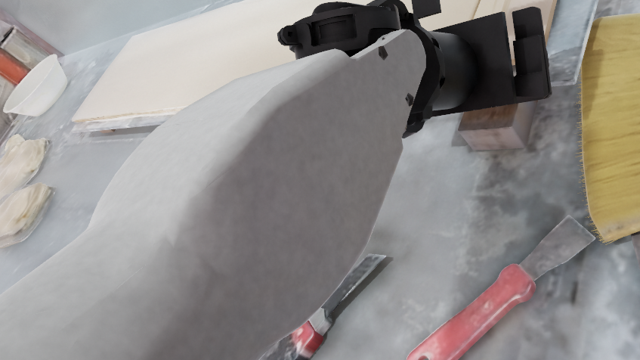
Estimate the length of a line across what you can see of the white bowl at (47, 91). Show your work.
True span ≈ 16.4 cm
Edges: (16, 113), (61, 67)
Apparent span = √((61 − 16)² + (113 − 67)²) = 64 px
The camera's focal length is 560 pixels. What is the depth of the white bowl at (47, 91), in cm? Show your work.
Distance from the camera = focal length × true span ÷ apparent span = 560 × 16.4 ÷ 64 = 143.5 cm
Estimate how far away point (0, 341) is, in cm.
17.5
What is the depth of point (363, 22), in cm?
30.2
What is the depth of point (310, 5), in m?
0.797
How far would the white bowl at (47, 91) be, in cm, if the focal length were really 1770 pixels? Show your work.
Distance from the camera = focal length × true span ÷ apparent span = 1770 × 16.4 ÷ 64 = 453.6 cm
